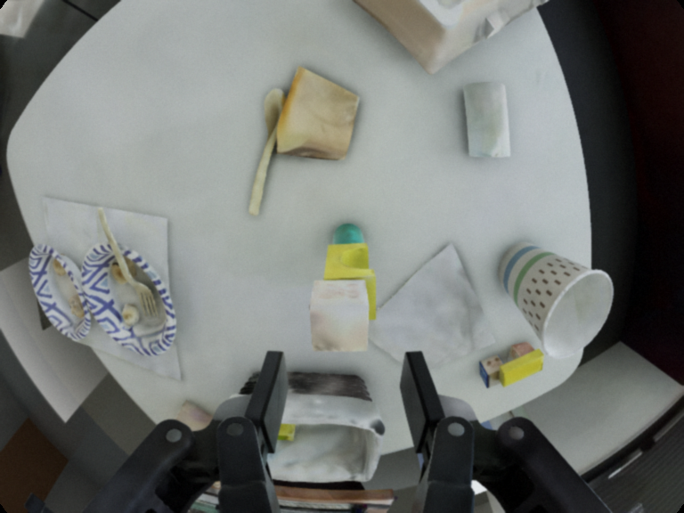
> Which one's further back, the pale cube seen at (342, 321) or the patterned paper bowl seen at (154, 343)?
The patterned paper bowl
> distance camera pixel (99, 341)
Roughly 33.3cm
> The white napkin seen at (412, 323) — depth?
Roughly 31.3cm
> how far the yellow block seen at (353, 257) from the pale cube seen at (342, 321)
Roughly 7.6cm
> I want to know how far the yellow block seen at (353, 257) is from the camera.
Roughly 20.7cm
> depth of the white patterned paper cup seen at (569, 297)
Roughly 23.7cm
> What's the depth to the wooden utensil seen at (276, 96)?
Roughly 22.9cm
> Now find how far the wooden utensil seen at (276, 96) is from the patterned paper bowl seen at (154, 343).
Roughly 30.7cm
